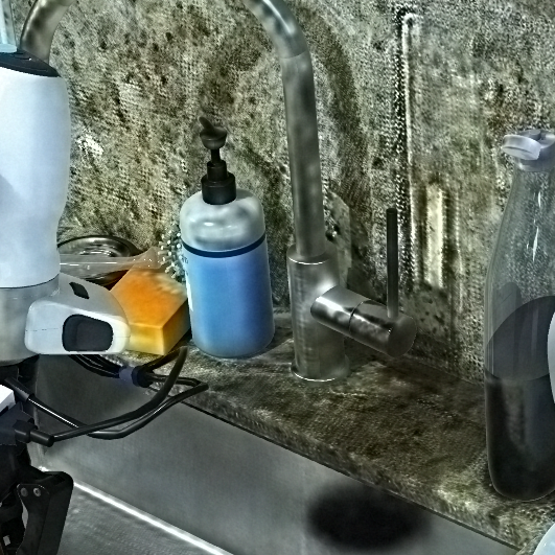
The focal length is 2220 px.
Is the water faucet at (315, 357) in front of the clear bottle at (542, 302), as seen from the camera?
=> No
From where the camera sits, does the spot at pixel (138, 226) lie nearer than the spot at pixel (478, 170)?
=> No
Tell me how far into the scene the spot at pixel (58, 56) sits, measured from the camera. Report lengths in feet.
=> 6
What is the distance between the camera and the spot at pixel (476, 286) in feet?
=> 5
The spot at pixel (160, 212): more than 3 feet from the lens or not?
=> Yes
